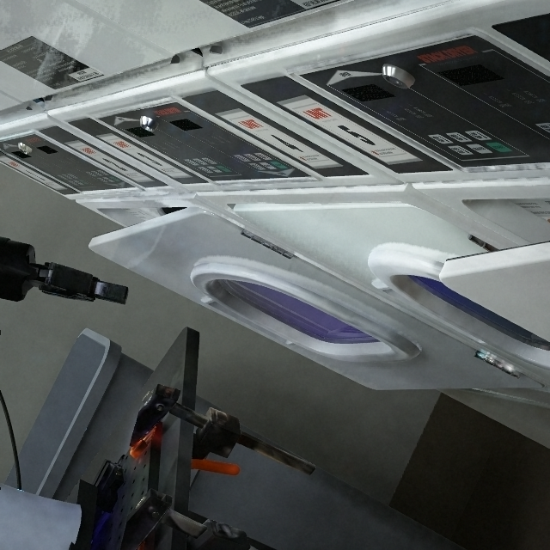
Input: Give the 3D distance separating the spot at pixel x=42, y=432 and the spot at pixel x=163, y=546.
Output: Approximately 1.13 metres.
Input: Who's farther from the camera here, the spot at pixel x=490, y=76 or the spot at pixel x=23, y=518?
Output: The spot at pixel x=23, y=518.
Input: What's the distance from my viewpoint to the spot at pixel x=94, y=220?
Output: Approximately 3.49 metres.
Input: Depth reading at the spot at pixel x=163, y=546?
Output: Approximately 2.28 metres.
